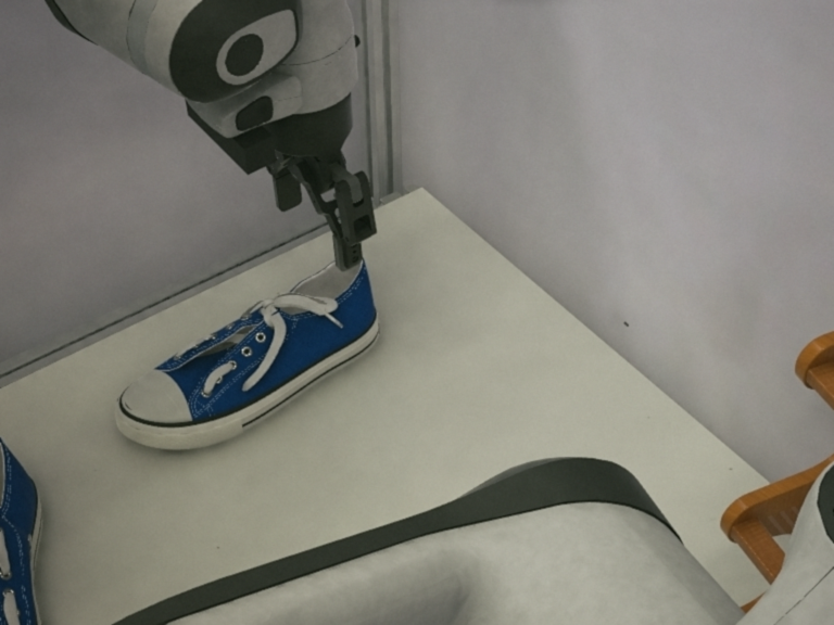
Along its longest axis, how long is the blue shoe near 294,329? Measure in feet. Return JSON. Answer: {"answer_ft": 0.8}
To grasp the blue shoe near 294,329, what opening width is needed? Measure in feet. Return JSON. Answer: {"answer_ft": 0.3}
